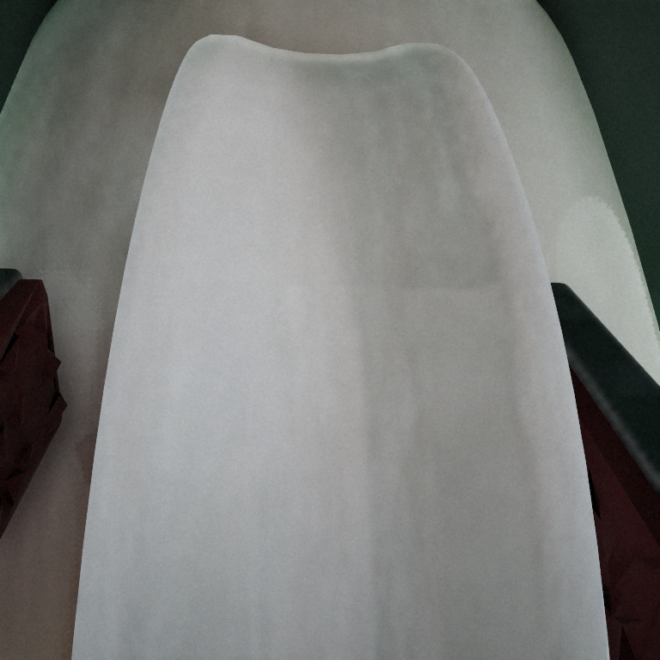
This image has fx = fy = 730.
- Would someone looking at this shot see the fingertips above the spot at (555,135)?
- no
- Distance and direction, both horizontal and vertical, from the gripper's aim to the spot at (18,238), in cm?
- 3.8 cm to the left and 0.1 cm up
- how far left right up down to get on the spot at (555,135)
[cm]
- 4.6 cm to the right and 1.1 cm up
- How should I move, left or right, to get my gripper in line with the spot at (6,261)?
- left
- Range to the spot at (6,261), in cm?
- 10.5 cm
